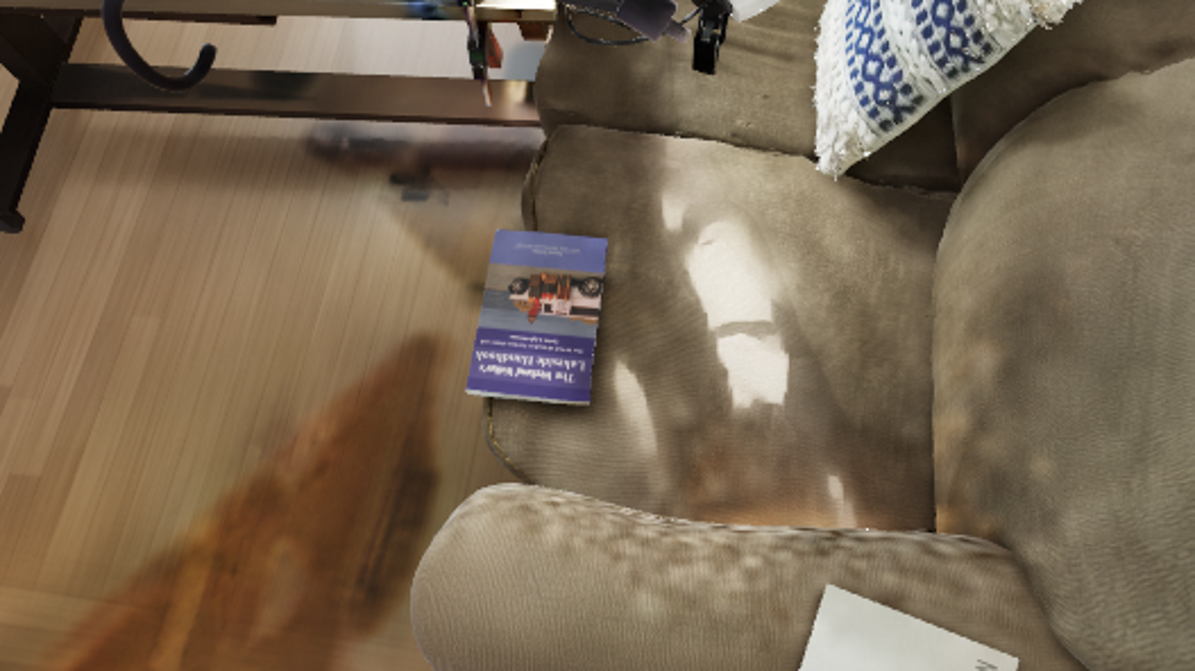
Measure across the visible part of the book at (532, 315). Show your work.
Actual span: about 15.6 cm
Opposite edges: (481, 309), (598, 323)
Apparent span = sqrt((598 - 481)^2 + (323 - 309)^2) = 118 px
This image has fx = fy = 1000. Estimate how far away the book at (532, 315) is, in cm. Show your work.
Depth = focal length * actual span / apparent span = 1000 * 15.6 / 118 = 132.2 cm
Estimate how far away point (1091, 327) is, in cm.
101.4
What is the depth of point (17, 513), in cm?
171.3
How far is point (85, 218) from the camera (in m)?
1.933
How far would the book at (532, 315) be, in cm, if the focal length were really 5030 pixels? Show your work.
Depth = focal length * actual span / apparent span = 5030 * 15.6 / 118 = 665.0 cm
